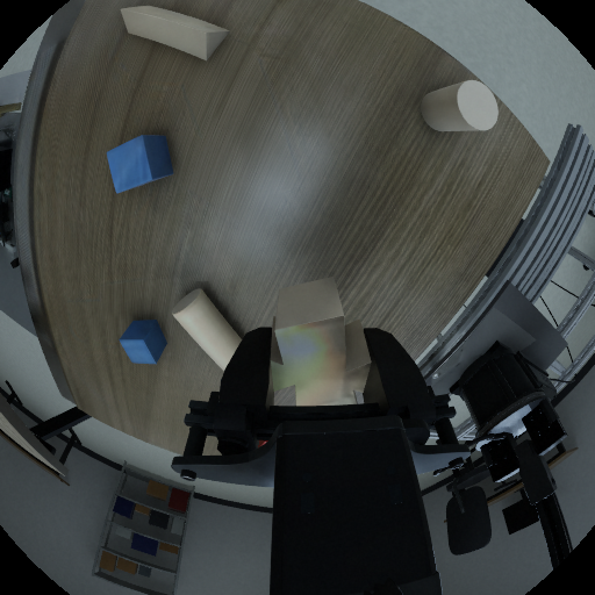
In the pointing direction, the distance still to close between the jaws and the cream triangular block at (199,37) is 6.3cm.
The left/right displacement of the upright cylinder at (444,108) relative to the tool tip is 7.2cm right.
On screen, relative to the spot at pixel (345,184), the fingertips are lower.
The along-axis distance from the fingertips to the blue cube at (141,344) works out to 5.2cm.
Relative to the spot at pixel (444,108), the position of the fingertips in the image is lower.
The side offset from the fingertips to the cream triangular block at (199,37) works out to 6.7cm left.
